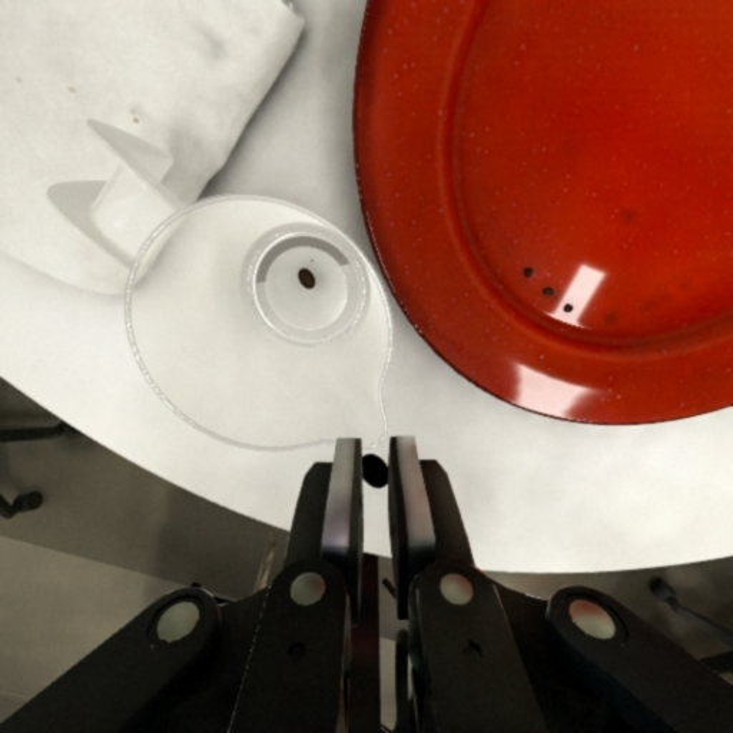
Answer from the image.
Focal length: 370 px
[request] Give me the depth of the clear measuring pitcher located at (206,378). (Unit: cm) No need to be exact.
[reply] 15 cm
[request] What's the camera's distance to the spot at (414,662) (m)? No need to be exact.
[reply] 0.06 m
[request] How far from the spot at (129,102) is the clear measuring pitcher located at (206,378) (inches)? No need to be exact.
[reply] 4 in
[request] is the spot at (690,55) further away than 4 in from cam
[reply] yep
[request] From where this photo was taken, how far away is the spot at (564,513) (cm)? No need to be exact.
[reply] 25 cm
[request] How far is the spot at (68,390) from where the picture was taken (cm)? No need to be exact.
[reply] 22 cm
